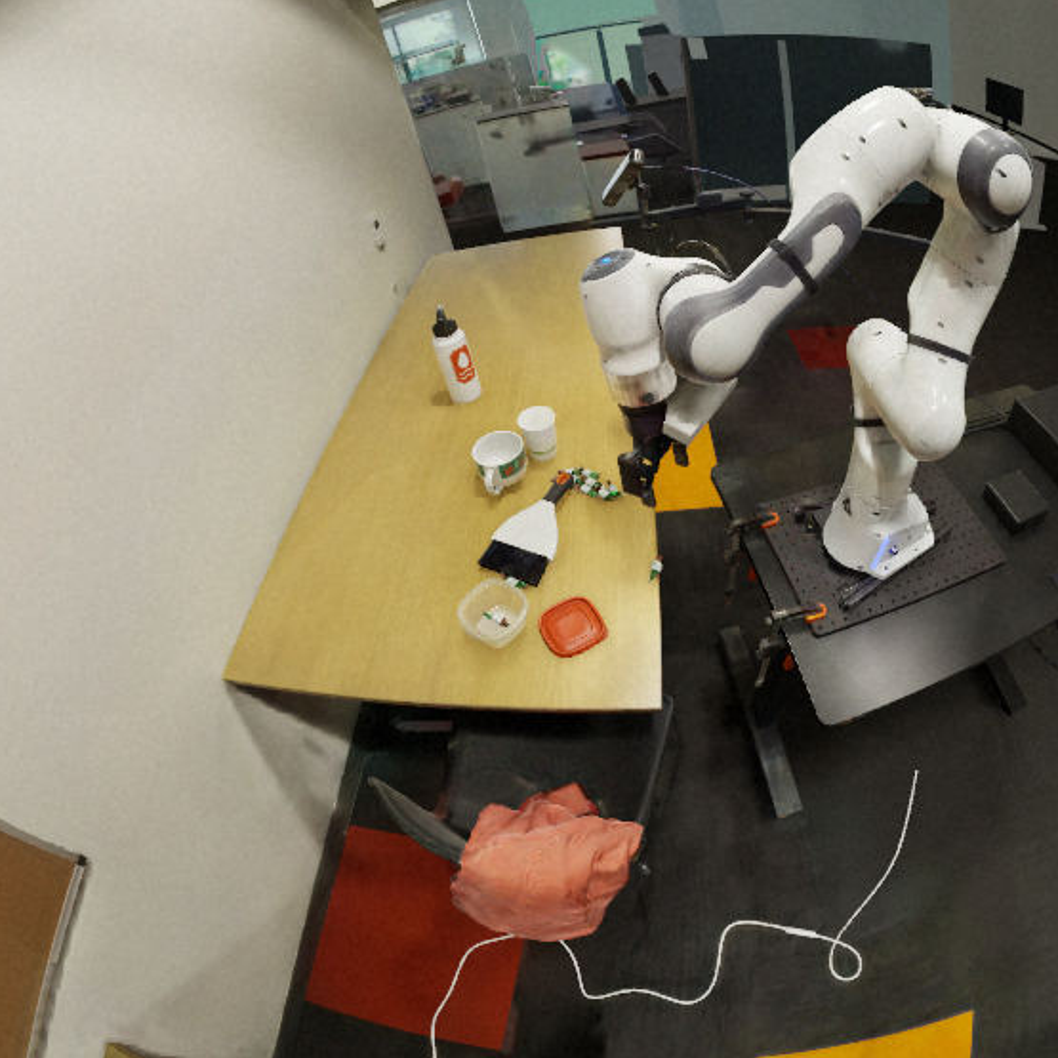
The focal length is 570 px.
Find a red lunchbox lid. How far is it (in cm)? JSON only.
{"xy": [565, 631], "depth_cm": 99.5}
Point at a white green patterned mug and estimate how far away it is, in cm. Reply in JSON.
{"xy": [492, 454], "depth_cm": 135.8}
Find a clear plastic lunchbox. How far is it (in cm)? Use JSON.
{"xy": [496, 593], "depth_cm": 106.0}
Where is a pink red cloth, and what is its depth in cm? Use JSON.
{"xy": [565, 881], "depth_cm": 61.5}
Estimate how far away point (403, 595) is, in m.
1.157
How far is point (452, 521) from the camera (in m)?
1.276
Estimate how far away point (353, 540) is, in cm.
131.2
